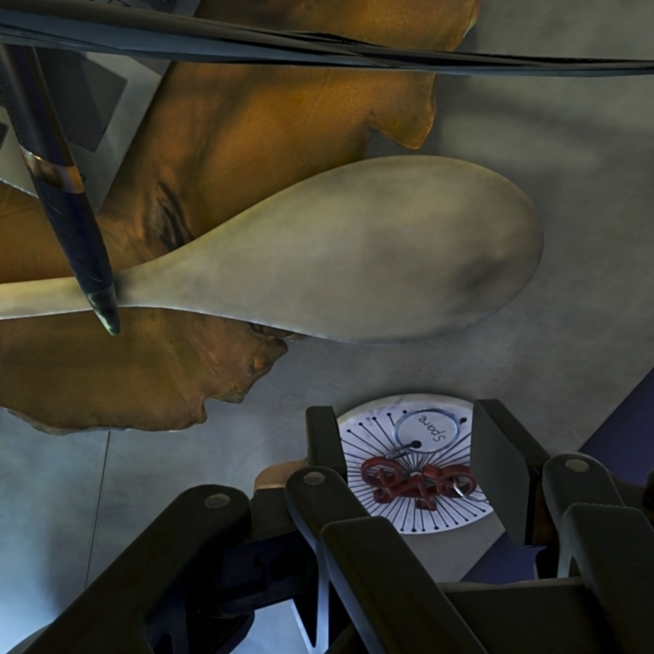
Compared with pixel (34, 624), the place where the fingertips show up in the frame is higher.
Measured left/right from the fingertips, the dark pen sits 90 millimeters left.
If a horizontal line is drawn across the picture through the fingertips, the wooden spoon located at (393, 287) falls above it.
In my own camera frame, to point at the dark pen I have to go up.
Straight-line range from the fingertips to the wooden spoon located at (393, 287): 46 millimeters.
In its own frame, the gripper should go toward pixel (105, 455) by 125 millimeters left and 75 millimeters down.
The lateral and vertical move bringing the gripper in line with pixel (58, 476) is 154 millimeters left and 91 millimeters down.
